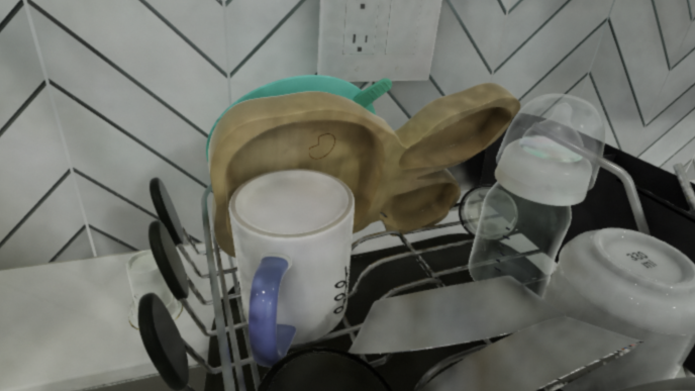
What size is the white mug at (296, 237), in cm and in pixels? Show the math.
True size ≈ 12.3 cm
Edges: (286, 168), (311, 341)
Apparent size = √((311 − 286)² + (341 − 168)²) = 175 px
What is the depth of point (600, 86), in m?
0.534
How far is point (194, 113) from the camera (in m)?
0.390
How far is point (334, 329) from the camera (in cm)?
35.2
